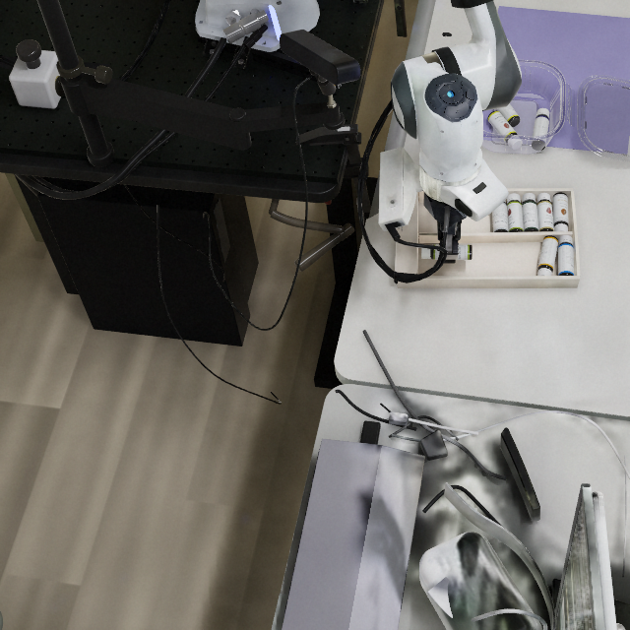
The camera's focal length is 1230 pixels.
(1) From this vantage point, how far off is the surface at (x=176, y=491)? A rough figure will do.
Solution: 2.6 metres.
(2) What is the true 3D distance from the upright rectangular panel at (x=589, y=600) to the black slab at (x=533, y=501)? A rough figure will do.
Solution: 0.5 metres.
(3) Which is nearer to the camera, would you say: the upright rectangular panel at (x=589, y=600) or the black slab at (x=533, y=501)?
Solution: The upright rectangular panel.
